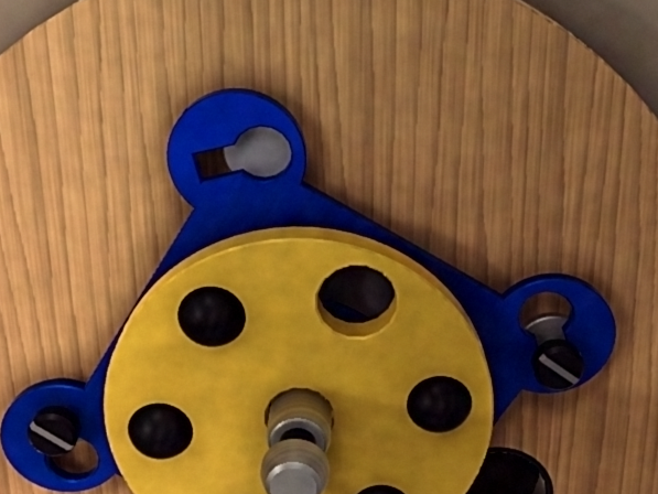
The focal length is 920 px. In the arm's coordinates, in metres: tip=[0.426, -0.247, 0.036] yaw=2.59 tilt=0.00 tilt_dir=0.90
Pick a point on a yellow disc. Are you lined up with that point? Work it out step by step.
Yellow disc: pixel (193, 447)
Going straight down, the gripper lands at: (373, 394)
Error right in the picture ≈ -0.036 m
Error up in the picture ≈ -0.009 m
Picture right, in the arm's axes = (cos(yaw), sin(yaw)) = (cos(2.59), sin(2.59)) = (-0.852, 0.524)
Picture up, in the arm's axes = (-sin(yaw), cos(yaw)) = (-0.524, -0.852)
Move = error right × picture right + error up × picture up = -0.036 × (-0.852, 0.524) + (-0.009) × (-0.524, -0.852) = (0.035, -0.011) m
Goal = tip + move = (0.426, -0.247) + (0.035, -0.011) = (0.461, -0.258) m
Distance to move = √(0.035² + (-0.011)²) = 0.037 m
Lined up (within 0.02 m)? 0.037 ≥ 0.02, so no
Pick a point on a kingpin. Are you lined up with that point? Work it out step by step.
Kingpin: pixel (302, 430)
Going straight down, the gripper lands at: (373, 394)
Error right in the picture ≈ -0.013 m
Error up in the picture ≈ -0.001 m
Picture right, in the arm's axes = (cos(yaw), sin(yaw)) = (cos(2.59), sin(2.59)) = (-0.852, 0.524)
Picture up, in the arm's axes = (-sin(yaw), cos(yaw)) = (-0.524, -0.852)
Move = error right × picture right + error up × picture up = -0.013 × (-0.852, 0.524) + (-0.001) × (-0.524, -0.852) = (0.012, -0.006) m
Goal = tip + move = (0.426, -0.247) + (0.012, -0.006) = (0.438, -0.253) m
Distance to move = √(0.012² + (-0.006)²) = 0.013 m
Lined up (within 0.02 m)? 0.013 < 0.02, so yes
